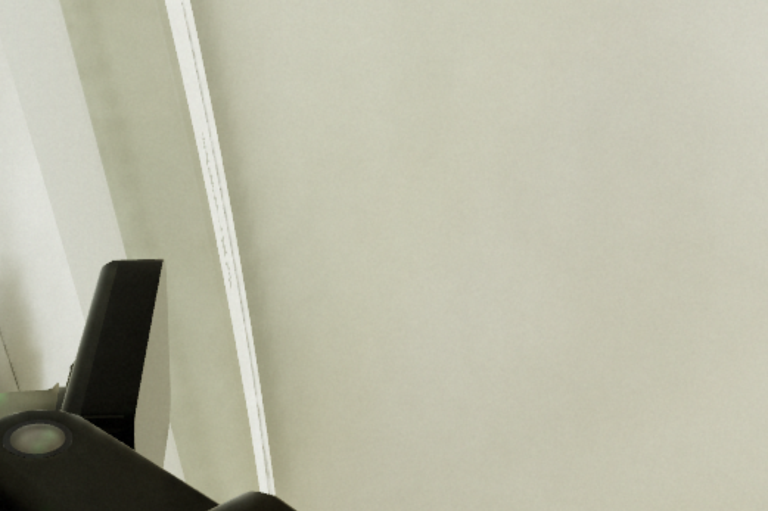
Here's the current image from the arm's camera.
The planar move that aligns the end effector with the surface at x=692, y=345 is twelve centimetres to the right and sixteen centimetres down.
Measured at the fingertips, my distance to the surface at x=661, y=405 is thirty-five centimetres.
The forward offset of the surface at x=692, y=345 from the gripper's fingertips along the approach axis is twenty-eight centimetres.
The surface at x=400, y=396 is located thirty-three centimetres from the end effector's fingertips.
